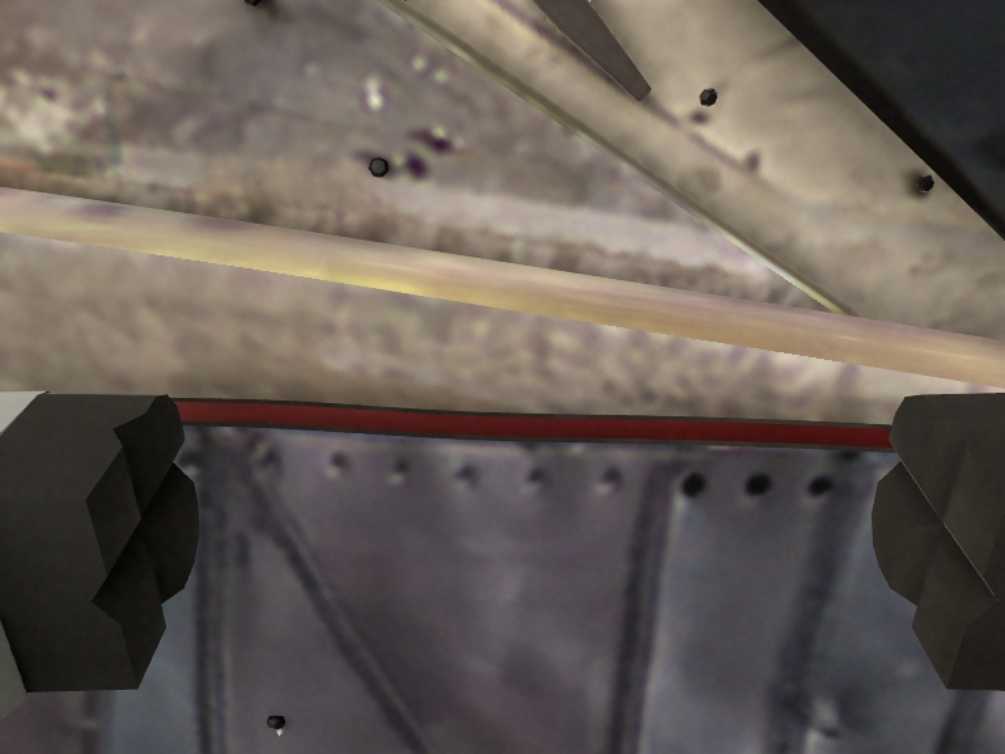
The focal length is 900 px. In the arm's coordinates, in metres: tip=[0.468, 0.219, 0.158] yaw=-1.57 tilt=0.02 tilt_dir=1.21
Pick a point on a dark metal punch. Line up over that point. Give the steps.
Dark metal punch: pixel (569, 22)
Going straight down, the gripper lands at: (530, 189)
Gap right in the image ≈ 0.006 m
Gap up in the image ≈ 0.025 m
Image right, in the arm's axes = (cos(yaw), sin(yaw)) = (cos(-1.57), sin(-1.57)) = (0.001, -1.000)
Image up, in the arm's axes = (-sin(yaw), cos(yaw)) = (1.000, 0.001)
Move = gap right * image right + gap up * image up = 0.006 * (0.001, -1.000) + 0.025 * (1.000, 0.001) = (0.025, -0.006) m
New position = tip + move = (0.468, 0.219) + (0.025, -0.006) = (0.493, 0.213) m
Length of the move = sqrt(0.025^2 + (-0.006)^2) = 0.026 m
Lined up before moving (within 0.02 m)? 0.026 >= 0.02, so no
